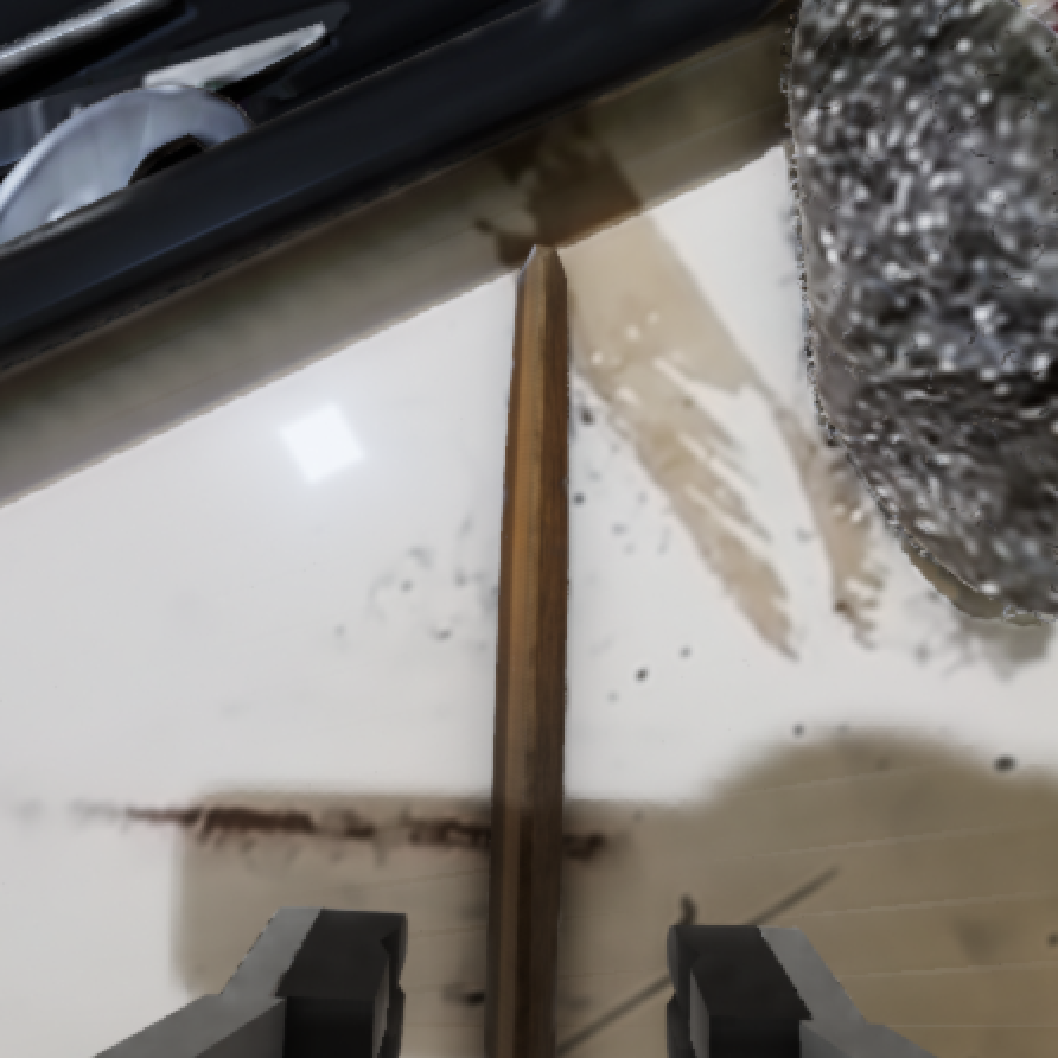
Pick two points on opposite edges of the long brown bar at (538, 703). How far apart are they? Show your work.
Actual span ≈ 1.3 cm
Opposite edges: (495, 702), (564, 705)
Apparent span = √((564 - 495)² + (705 - 702)²) = 69 px
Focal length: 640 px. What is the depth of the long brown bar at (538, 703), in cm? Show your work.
Distance from the camera = focal length × actual span / apparent span = 640 × 1.3 / 69 = 12.1 cm
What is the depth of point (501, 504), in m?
0.133
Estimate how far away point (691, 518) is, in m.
0.132
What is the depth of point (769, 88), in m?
0.141
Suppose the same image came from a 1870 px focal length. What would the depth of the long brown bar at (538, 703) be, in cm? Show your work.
Distance from the camera = focal length × actual span / apparent span = 1870 × 1.3 / 69 = 35.2 cm
